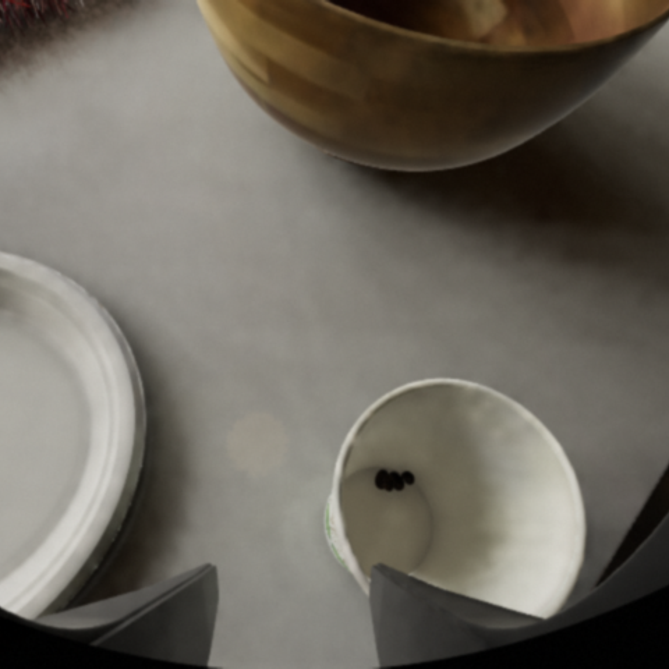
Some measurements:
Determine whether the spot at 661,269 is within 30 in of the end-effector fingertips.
yes
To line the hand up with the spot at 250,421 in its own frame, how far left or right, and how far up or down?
27 mm to the left; 59 mm down.
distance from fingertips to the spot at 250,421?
169 mm.
